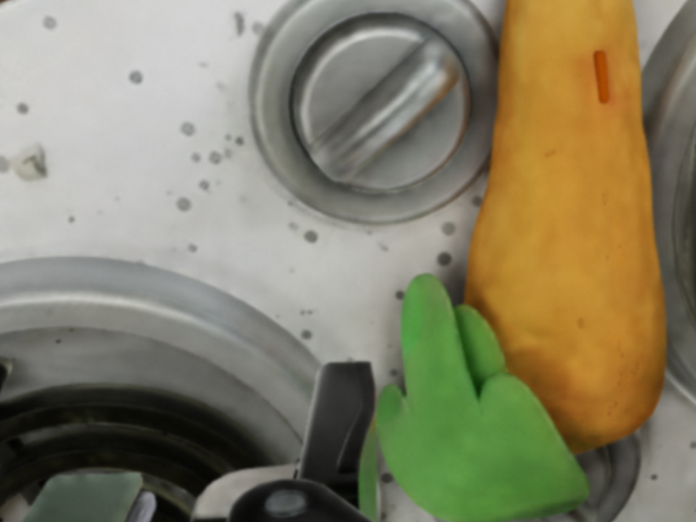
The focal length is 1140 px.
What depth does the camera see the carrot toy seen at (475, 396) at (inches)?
approx. 9in
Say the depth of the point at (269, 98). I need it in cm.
approx. 23cm
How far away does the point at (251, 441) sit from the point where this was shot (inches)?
approx. 10in
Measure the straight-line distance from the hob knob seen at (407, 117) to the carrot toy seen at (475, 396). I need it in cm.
approx. 6cm
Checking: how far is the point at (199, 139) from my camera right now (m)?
approx. 0.24m
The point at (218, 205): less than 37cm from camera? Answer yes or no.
yes
